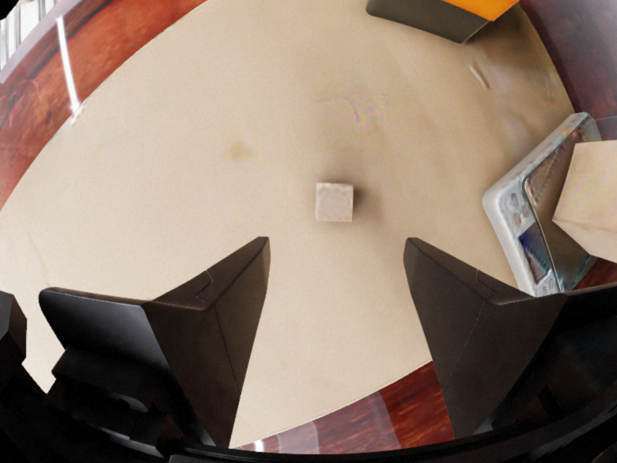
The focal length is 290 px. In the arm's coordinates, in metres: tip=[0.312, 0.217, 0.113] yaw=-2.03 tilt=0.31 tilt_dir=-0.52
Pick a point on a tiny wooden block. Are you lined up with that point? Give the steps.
Tiny wooden block: at (328, 207)
Going straight down, the gripper lands at: (328, 227)
Error right in the picture ≈ -0.002 m
Error up in the picture ≈ 0.013 m
Picture right, in the arm's axes = (cos(yaw), sin(yaw)) = (cos(-2.03), sin(-2.03)) = (-0.443, -0.896)
Picture up, in the arm's axes = (-sin(yaw), cos(yaw)) = (0.896, -0.443)
Move = error right × picture right + error up × picture up = -0.002 × (-0.443, -0.896) + 0.013 × (0.896, -0.443) = (0.013, -0.004) m
Target = tip + move = (0.312, 0.217) + (0.013, -0.004) = (0.325, 0.213) m
Distance to move = √(0.013² + (-0.004)²) = 0.014 m
Lined up (within 0.02 m)? 0.014 < 0.02, so yes
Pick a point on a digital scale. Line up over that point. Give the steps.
Digital scale: at (535, 241)
Going straight down, the gripper lands at: (328, 227)
Error right in the picture ≈ 0.135 m
Error up in the picture ≈ -0.006 m
Picture right, in the arm's axes = (cos(yaw), sin(yaw)) = (cos(-2.03), sin(-2.03)) = (-0.443, -0.896)
Picture up, in the arm's axes = (-sin(yaw), cos(yaw)) = (0.896, -0.443)
Move = error right × picture right + error up × picture up = 0.135 × (-0.443, -0.896) + (-0.006) × (0.896, -0.443) = (-0.065, -0.118) m
Target = tip + move = (0.312, 0.217) + (-0.065, -0.118) = (0.247, 0.099) m
Distance to move = √((-0.065)² + (-0.118)²) = 0.135 m
Lined up before the move (within 0.02 m)? 0.135 ≥ 0.02, so no
